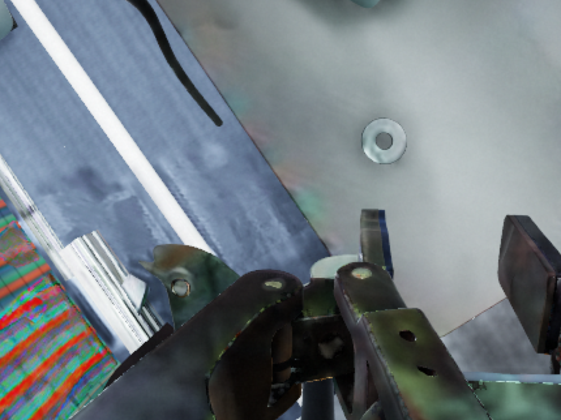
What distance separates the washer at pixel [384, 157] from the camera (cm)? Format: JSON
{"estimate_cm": 23.7}

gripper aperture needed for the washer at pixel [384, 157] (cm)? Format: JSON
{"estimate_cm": 1.9}

